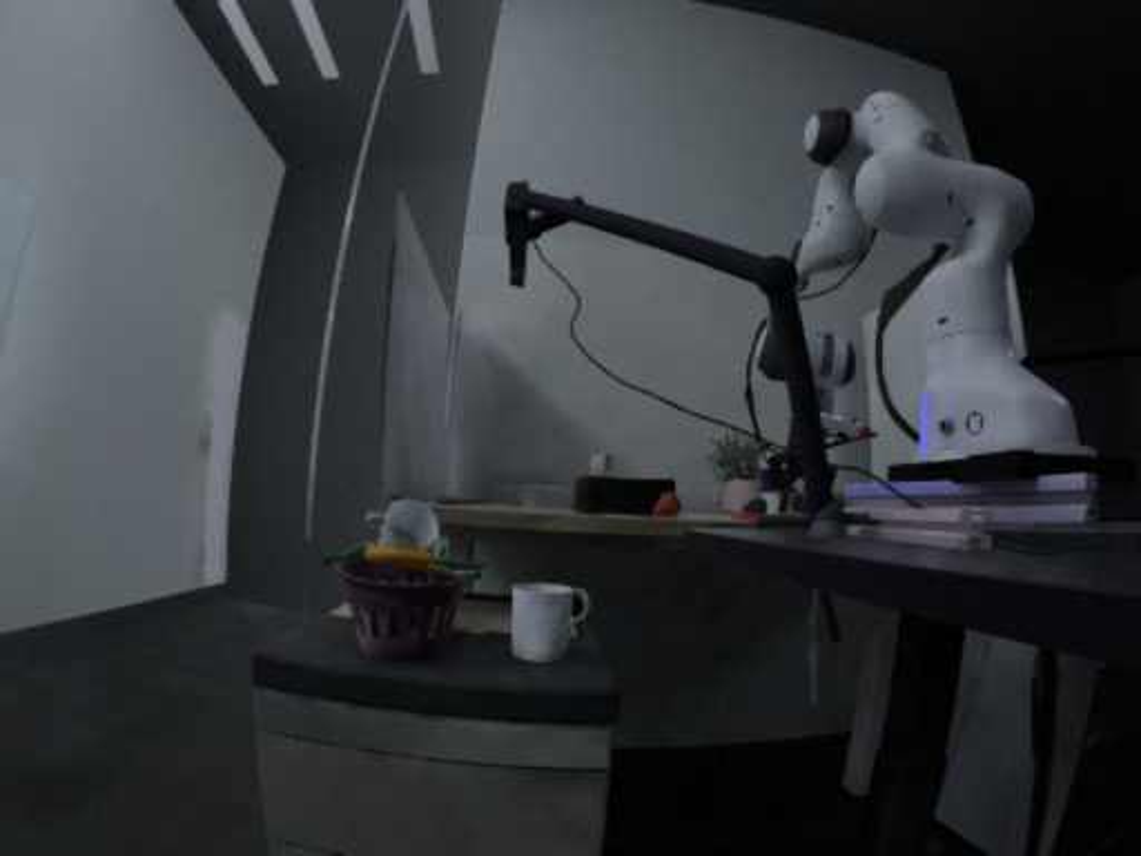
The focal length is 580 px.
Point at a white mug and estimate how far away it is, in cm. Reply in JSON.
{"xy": [535, 605], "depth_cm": 63.0}
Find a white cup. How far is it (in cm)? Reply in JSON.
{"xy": [411, 518], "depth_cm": 76.0}
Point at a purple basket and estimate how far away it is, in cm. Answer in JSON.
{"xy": [420, 647], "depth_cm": 58.4}
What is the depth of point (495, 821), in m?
0.50
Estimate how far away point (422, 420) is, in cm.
122.3
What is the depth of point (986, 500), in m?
0.46
